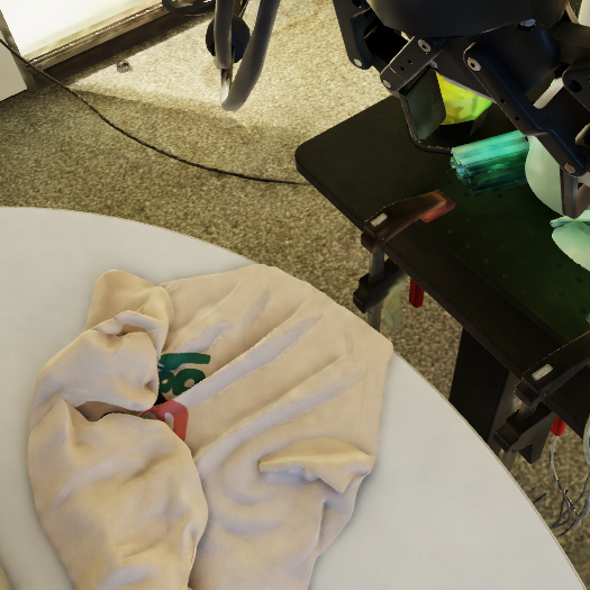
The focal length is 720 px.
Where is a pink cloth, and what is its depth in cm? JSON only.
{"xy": [261, 396], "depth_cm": 69.3}
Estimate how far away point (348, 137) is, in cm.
88.3
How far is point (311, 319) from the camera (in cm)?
73.6
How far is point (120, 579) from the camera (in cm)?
57.0
